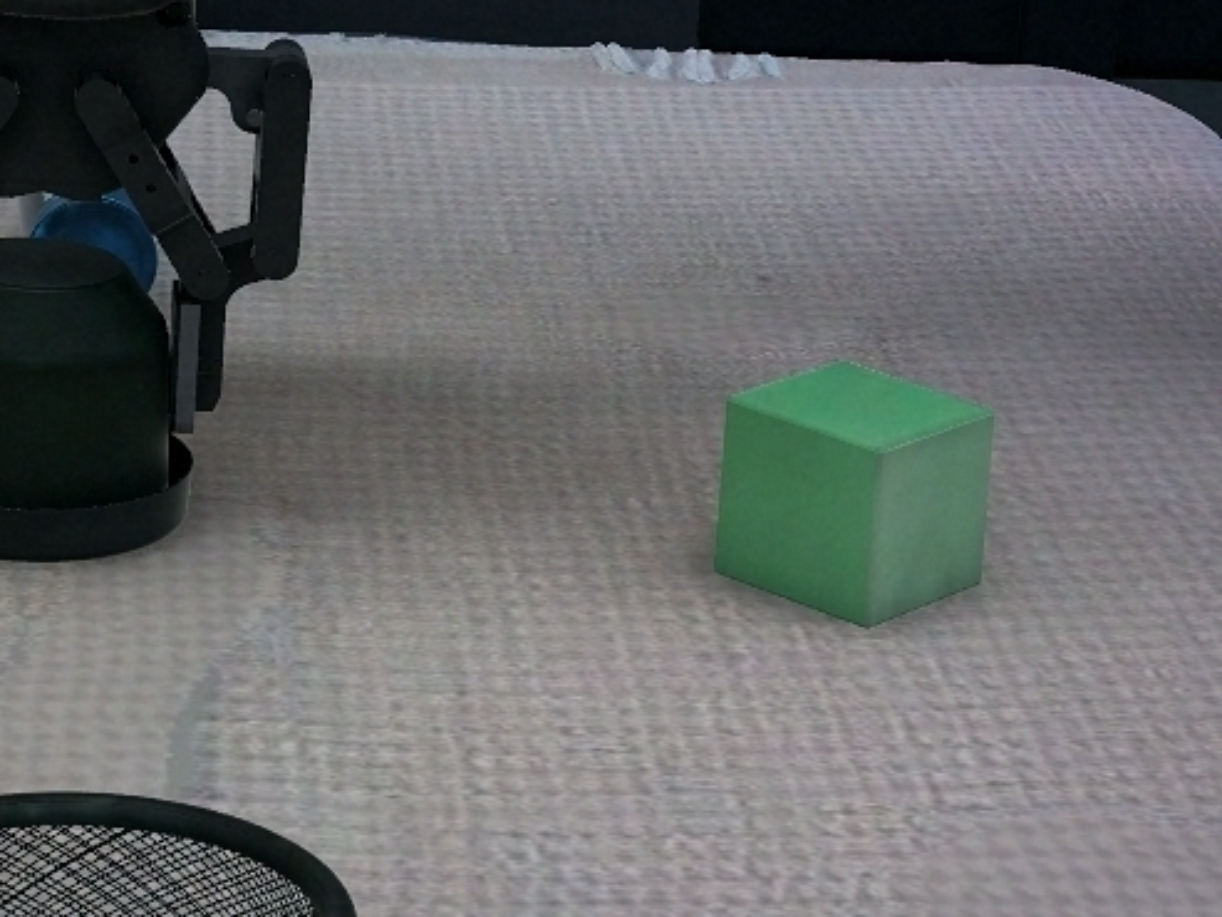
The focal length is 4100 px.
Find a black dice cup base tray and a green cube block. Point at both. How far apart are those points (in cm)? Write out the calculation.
Black dice cup base tray: pixel (58, 529), depth ≈ 106.6 cm
Green cube block: pixel (841, 467), depth ≈ 105.2 cm
Gap in the image plane ≈ 20.3 cm
Depth gap = 106.6 - 105.2 = 1.4 cm
Total distance = √(gap in the image plane² + depth gap²) = √(20.3² + 1.4²) = 20.3 cm
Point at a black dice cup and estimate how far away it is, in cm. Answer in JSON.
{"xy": [80, 415], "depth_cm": 106.3}
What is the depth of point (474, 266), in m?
1.340
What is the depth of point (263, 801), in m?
0.940
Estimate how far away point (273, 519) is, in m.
1.111
